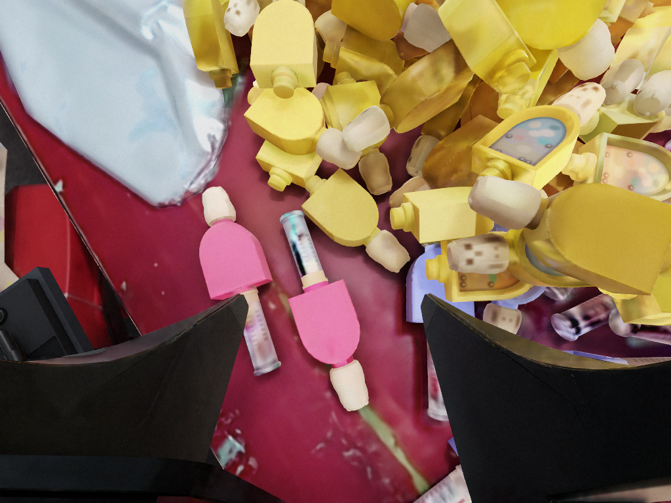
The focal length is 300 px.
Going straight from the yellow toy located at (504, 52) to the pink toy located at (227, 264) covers 9.6 in.
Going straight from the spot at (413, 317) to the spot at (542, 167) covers 5.4 in.
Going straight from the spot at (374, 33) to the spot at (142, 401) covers 11.8 in.
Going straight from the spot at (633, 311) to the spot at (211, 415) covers 10.6 in.
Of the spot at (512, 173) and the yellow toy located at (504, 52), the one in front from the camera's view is the yellow toy located at (504, 52).
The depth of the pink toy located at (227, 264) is 10.2 in.
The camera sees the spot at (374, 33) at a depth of 10.2 in.
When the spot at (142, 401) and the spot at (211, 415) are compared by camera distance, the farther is the spot at (211, 415).
